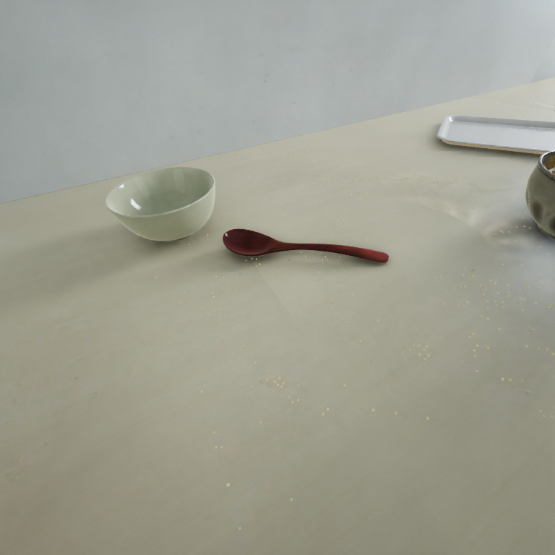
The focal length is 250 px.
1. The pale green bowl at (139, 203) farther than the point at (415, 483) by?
7.4 in.
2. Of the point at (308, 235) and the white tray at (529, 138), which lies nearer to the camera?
The point at (308, 235).
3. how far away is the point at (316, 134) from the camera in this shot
22.8 in.
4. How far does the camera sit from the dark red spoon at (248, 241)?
11.5 in.
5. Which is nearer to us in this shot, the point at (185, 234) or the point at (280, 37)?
The point at (185, 234).
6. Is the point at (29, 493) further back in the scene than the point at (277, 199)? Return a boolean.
False
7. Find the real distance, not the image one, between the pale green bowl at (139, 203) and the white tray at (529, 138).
28.0 in.
